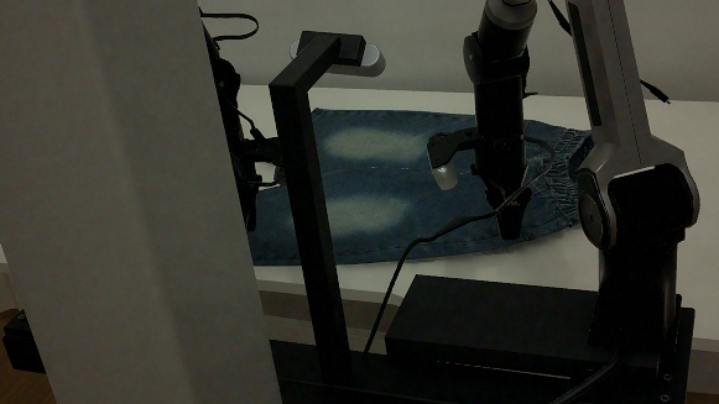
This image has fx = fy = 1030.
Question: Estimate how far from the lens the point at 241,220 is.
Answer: 750 millimeters

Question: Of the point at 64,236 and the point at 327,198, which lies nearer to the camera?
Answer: the point at 64,236

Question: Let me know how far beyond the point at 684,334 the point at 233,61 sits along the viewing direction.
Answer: 945 millimeters

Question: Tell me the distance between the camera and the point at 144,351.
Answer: 690 millimeters

